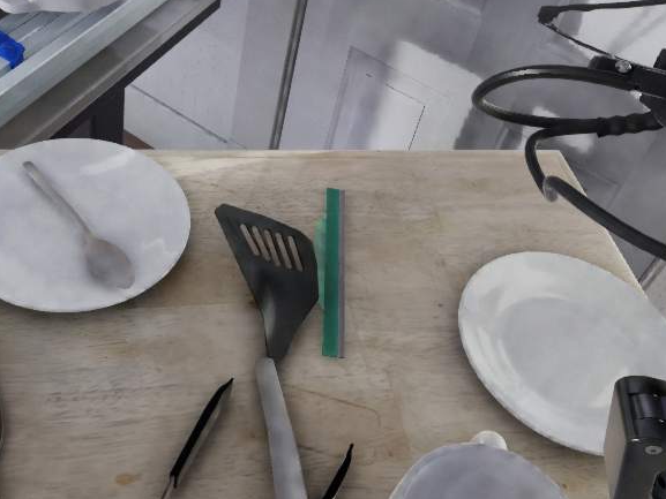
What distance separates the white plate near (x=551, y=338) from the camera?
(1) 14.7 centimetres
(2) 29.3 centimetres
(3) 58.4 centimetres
3
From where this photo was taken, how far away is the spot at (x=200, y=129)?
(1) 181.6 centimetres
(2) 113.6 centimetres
1
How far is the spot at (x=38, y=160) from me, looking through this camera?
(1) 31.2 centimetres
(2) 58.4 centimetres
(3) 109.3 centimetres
2
